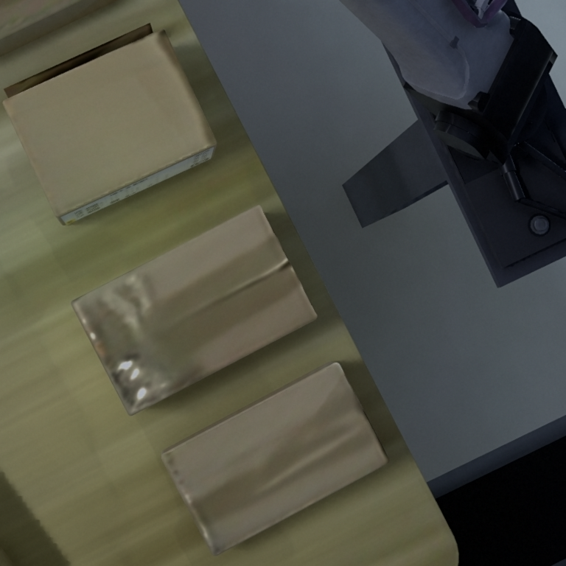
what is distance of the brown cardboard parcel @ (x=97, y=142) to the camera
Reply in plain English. 120.2cm.
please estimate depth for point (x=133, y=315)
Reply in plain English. Maybe 119.1cm.
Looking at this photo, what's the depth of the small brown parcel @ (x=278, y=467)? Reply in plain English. It's 122.8cm away.
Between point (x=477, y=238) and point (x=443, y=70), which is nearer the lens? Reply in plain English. I'd say point (x=443, y=70).
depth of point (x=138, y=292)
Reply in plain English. 119.2cm or so.
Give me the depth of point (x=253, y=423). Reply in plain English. Its depth is about 122.8cm.
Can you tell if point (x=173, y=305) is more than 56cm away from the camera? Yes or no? yes
